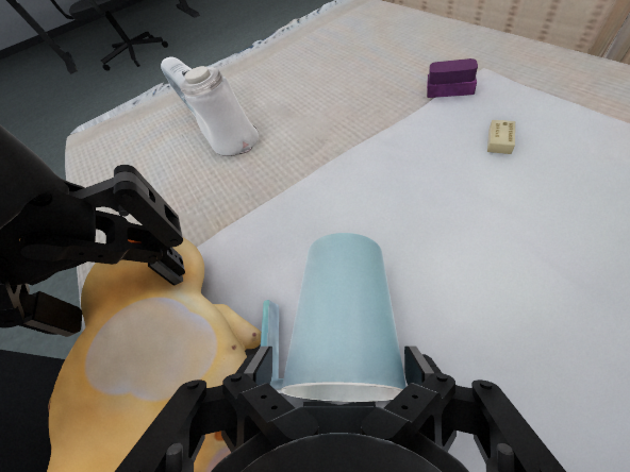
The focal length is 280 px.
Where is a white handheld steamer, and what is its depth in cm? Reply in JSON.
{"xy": [204, 104], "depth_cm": 34.6}
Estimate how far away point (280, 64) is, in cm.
54.4
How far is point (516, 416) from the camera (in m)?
0.11
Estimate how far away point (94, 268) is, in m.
0.24
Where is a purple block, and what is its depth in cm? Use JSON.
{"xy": [447, 85], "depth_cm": 38.0}
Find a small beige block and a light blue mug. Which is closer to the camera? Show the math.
Small beige block: pixel (501, 144), depth ≈ 30.7 cm
Light blue mug: pixel (327, 361), depth ≈ 15.5 cm
Comparison: 15.5 < 30.7
Answer: light blue mug
